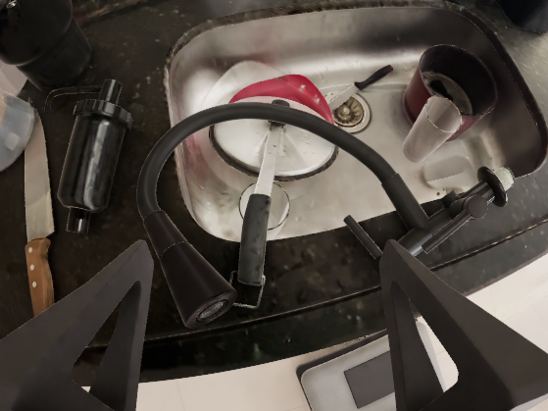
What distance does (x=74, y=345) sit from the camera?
64 millimetres

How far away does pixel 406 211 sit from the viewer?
309 mm

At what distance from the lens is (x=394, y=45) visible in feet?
1.774

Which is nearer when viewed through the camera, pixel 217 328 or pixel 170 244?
pixel 170 244

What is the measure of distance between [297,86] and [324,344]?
1.397 feet

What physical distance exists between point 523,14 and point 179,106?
635 mm

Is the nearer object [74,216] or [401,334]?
[401,334]

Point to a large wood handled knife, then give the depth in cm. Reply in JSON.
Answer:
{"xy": [40, 271], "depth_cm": 29.0}

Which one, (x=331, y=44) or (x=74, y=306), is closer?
(x=74, y=306)

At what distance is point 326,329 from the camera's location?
0.935 ft

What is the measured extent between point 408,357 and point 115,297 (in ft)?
0.318

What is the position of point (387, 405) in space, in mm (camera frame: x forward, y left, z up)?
(900, -383, -672)

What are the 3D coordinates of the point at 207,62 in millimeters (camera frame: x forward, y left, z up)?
(474, 106, 228)

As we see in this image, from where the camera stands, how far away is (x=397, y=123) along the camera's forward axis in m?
0.544

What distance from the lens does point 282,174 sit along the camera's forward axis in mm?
413

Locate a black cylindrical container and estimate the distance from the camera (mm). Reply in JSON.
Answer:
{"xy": [90, 154], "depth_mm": 283}

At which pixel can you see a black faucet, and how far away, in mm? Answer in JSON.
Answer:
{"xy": [161, 232], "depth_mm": 267}

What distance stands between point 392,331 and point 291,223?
1.277 feet

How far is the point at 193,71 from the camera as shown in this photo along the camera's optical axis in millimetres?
467

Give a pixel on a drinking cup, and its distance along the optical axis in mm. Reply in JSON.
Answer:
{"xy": [437, 120], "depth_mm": 464}

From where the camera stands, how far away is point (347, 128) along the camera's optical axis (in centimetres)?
53.7
